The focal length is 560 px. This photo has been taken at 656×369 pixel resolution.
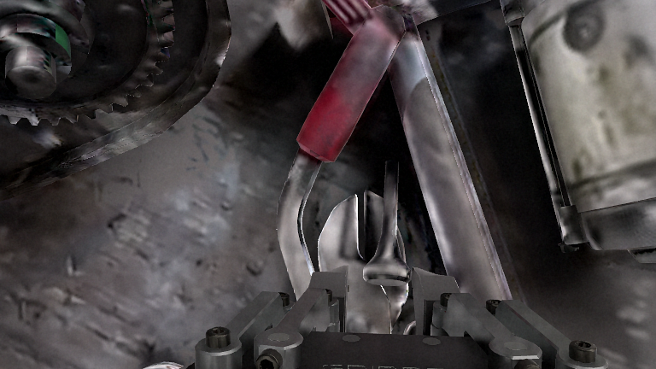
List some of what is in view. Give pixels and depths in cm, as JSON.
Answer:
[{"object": "engine valve", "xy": [380, 266], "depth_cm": 23.5}]

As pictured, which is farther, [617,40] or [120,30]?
[617,40]

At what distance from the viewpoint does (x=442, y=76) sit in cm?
28.0

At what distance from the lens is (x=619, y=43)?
0.690 ft

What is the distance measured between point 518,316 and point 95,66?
147 mm

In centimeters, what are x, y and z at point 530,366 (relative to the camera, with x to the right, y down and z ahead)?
(4.1, 3.7, 11.5)

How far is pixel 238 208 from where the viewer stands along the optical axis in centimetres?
27.7

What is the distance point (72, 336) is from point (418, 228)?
17.6 cm

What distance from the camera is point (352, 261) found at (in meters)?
0.255

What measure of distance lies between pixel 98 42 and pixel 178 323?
0.148 metres

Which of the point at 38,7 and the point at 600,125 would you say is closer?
the point at 38,7

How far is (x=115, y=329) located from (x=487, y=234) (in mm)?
181

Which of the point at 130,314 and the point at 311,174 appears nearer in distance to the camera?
the point at 311,174

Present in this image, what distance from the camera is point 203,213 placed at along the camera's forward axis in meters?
0.277

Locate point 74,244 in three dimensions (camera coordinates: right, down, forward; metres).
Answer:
(-0.126, 0.030, 0.279)

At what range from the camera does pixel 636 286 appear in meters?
0.260

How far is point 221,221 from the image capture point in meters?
0.276

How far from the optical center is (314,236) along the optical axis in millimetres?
272
